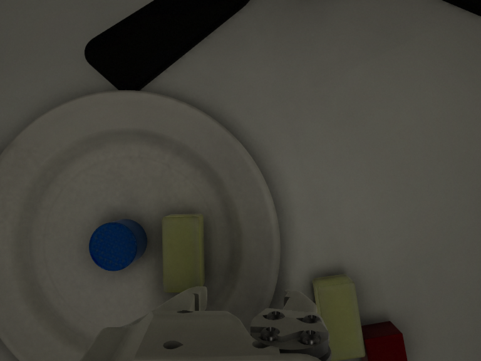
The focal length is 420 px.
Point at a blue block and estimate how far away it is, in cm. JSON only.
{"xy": [104, 244], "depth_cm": 21.9}
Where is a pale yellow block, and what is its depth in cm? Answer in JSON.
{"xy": [190, 273], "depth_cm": 21.9}
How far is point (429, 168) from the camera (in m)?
0.237
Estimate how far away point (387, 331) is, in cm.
22.4
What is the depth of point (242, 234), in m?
0.233
